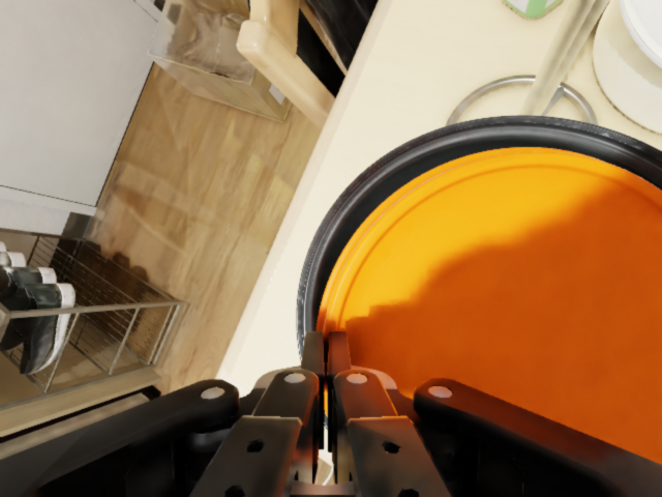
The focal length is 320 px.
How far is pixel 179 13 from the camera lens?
1300 millimetres

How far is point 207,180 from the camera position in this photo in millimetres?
1422

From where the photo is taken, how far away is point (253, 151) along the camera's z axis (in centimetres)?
135.7

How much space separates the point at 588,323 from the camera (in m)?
0.122

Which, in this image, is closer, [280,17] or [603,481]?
[603,481]

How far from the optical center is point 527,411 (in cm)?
6.5

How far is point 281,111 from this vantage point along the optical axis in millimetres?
1282

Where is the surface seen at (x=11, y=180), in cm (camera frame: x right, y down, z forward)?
(-127.9, -27.2, 130.1)

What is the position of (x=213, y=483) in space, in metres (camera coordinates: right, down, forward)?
(-0.015, 0.031, 0.042)

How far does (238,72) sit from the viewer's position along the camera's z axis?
3.922 ft

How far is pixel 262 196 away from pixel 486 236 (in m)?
1.265

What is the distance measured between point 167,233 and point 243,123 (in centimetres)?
59.8

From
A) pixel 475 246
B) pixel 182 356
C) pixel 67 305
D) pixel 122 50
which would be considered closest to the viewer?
pixel 475 246

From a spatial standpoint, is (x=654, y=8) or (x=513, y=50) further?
(x=513, y=50)

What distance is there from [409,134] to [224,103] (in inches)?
51.03

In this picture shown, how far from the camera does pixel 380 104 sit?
370mm

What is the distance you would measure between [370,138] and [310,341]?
1.004ft
